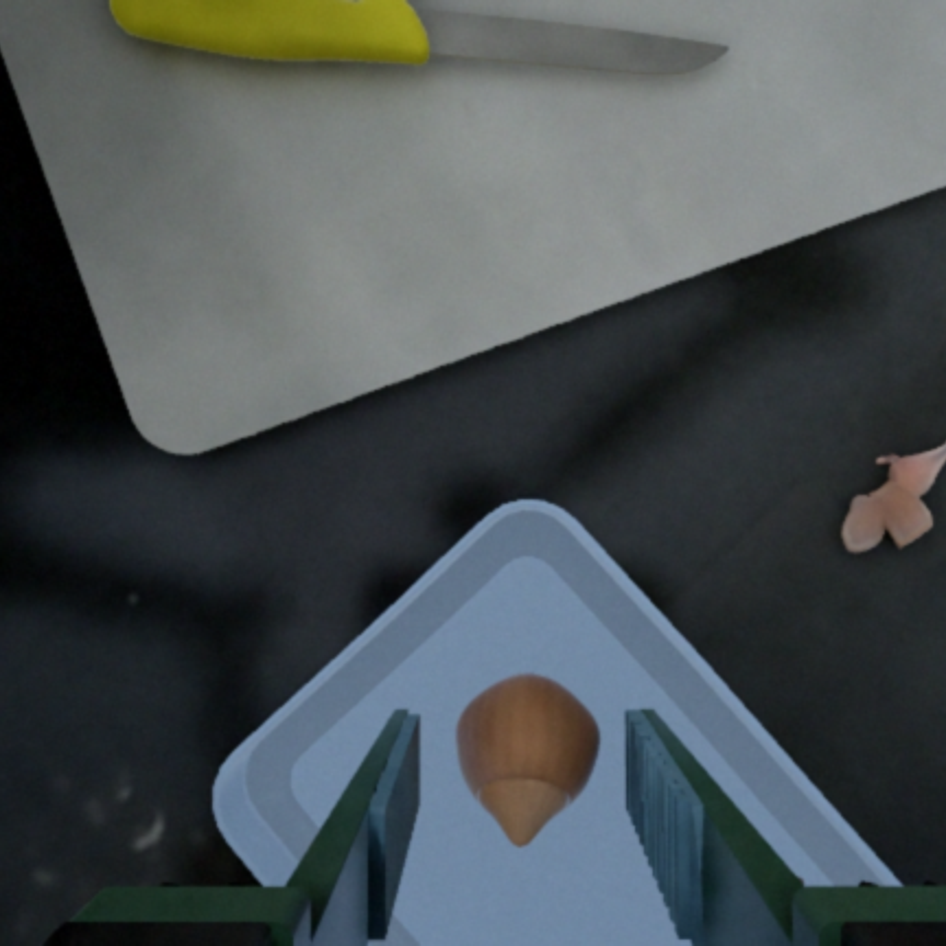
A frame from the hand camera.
What gripper opening do I need for the small orange brown onion at (535, 760)?
=> ~1.3 in
Along the viewing direction, how far away is the white cutting board?
=> ~7.1 in
Given the knife and the small orange brown onion at (535, 760), return the one closer to the camera.
=> the small orange brown onion
